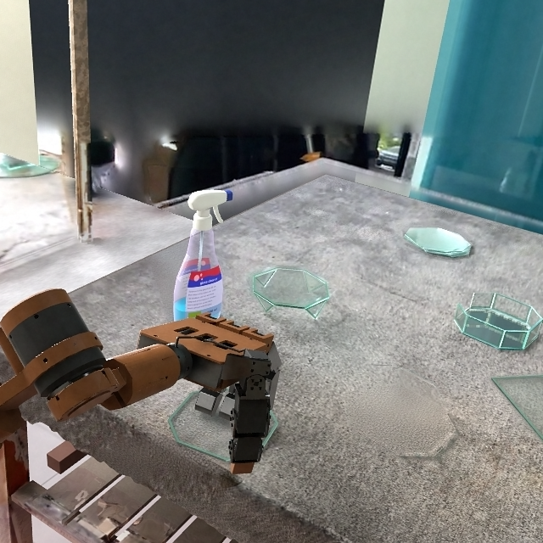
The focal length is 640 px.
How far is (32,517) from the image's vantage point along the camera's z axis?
5.583 feet

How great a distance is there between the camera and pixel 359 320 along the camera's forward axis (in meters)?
1.246

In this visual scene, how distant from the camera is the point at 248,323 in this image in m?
1.193

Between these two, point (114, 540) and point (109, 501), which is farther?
point (109, 501)

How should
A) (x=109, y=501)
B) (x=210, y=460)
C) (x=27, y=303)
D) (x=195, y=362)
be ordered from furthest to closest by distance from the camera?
(x=109, y=501) → (x=210, y=460) → (x=195, y=362) → (x=27, y=303)

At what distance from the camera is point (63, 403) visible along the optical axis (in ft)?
1.819

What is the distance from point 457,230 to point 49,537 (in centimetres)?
134.1

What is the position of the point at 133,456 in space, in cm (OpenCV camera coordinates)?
(-20.0, 26.9, 92.8)

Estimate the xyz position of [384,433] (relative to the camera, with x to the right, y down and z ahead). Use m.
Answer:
(0.169, 0.241, 0.954)

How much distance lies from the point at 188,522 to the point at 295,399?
91.4 centimetres

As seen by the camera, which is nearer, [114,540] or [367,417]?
[367,417]

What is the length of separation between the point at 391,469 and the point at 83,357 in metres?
0.503

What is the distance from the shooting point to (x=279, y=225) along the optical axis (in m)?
1.637

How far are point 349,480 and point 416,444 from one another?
136 millimetres

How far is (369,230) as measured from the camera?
1.667m

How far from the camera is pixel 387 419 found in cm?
98.3

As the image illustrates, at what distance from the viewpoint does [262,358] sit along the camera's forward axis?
72.2cm
